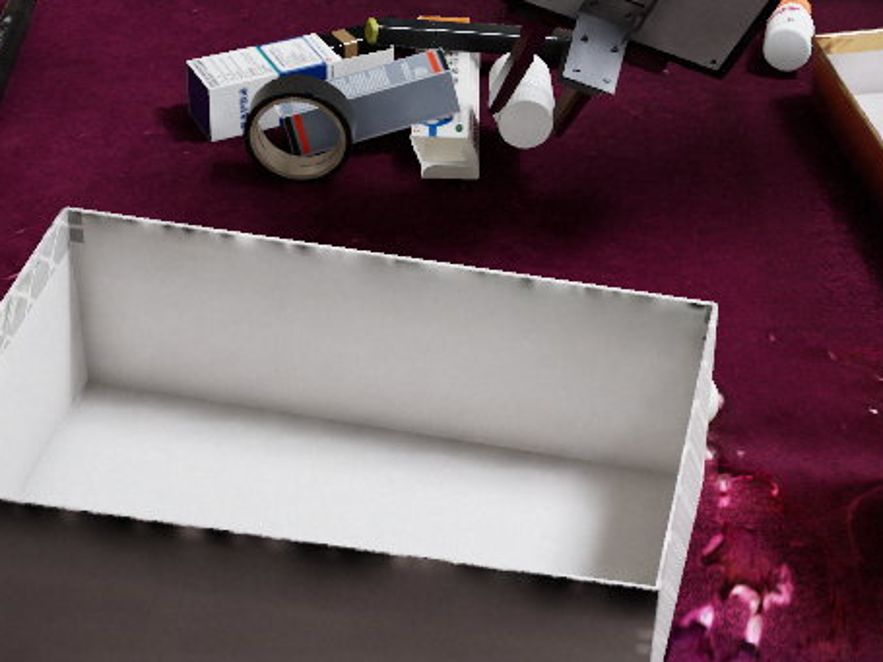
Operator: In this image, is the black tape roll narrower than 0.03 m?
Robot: No.
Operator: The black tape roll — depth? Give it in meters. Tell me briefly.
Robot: 1.20 m from the camera.
